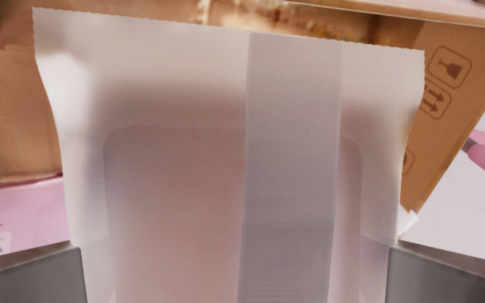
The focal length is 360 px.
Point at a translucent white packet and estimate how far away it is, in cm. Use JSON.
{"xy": [277, 201], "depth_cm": 6.3}
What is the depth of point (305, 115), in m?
0.068
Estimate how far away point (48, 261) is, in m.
0.060
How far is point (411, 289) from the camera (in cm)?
6.3
